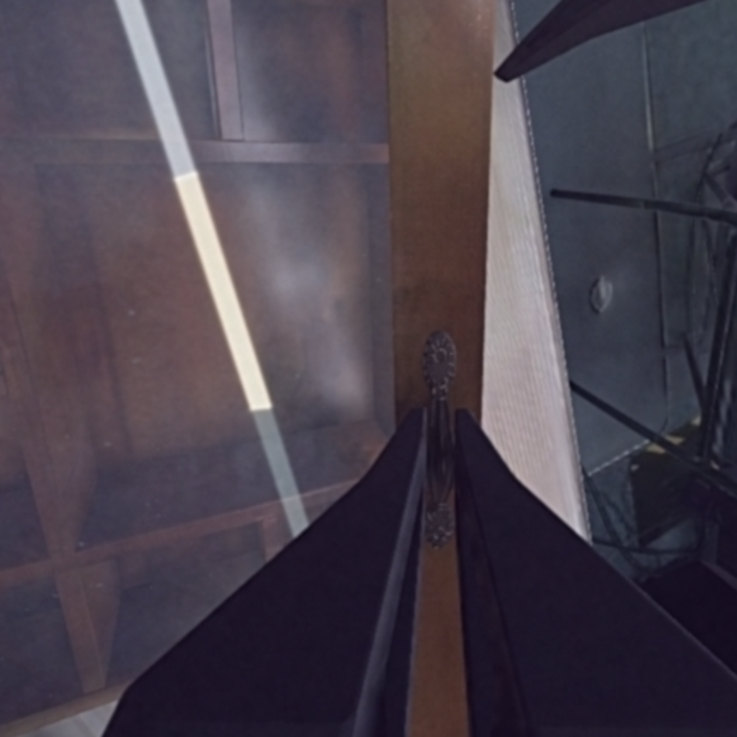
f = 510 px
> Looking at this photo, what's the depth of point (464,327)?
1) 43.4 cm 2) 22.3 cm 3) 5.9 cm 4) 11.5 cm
4
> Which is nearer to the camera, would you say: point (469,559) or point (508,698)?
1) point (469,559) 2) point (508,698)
2
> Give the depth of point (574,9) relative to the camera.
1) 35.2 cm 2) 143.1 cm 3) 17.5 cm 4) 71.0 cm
3
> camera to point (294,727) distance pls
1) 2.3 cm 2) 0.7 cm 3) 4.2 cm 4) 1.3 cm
3
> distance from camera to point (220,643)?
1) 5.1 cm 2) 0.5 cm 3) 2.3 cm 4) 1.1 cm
1
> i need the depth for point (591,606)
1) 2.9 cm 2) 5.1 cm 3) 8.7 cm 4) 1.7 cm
2
